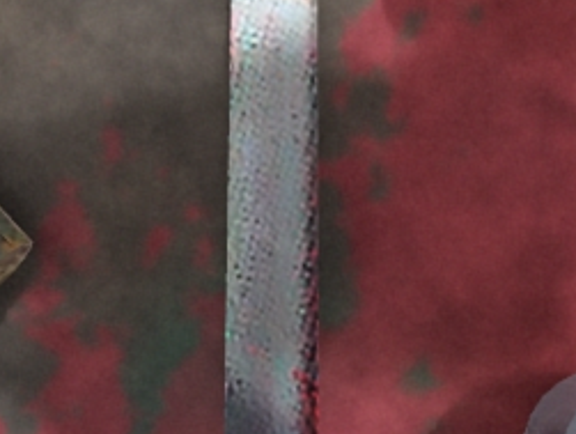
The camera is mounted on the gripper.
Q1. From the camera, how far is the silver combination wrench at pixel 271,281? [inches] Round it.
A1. It's 4 in away.

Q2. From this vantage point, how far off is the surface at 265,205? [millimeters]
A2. That's 110 mm.

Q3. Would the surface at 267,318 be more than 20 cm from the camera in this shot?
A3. nope

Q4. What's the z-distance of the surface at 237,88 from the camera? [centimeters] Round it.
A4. About 11 cm from the camera.

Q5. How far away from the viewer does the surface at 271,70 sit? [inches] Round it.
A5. Close to 4 in.

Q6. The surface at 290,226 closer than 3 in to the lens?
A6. nope

